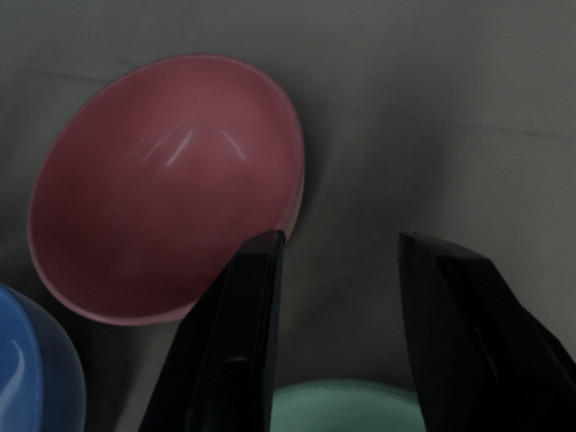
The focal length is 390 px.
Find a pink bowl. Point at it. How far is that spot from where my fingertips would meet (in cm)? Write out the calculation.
Where the fingertips would meet: pixel (335, 247), depth ≈ 10.4 cm
Pink bowl: pixel (111, 252), depth ≈ 20.6 cm
Forward = object depth - fingertip depth = 20.6 - 10.4 = 10.2 cm
Right of the fingertips ≈ -10.7 cm
Down from the fingertips ≈ 1.1 cm
Straight-line distance = √(forward² + right² + down²) = √(10.2² + (-10.7)² + 1.1²) = 14.8 cm
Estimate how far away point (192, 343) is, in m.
0.063
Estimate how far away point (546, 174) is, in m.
0.186
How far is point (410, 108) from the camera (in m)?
0.218
